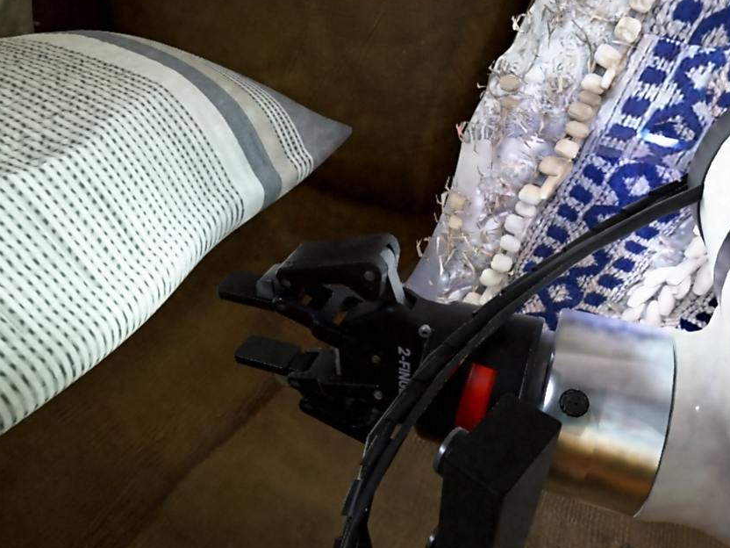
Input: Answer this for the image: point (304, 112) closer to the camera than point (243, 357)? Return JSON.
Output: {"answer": false}
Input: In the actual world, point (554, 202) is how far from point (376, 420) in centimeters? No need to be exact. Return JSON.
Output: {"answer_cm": 25}
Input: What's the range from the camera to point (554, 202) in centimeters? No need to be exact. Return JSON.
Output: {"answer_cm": 43}
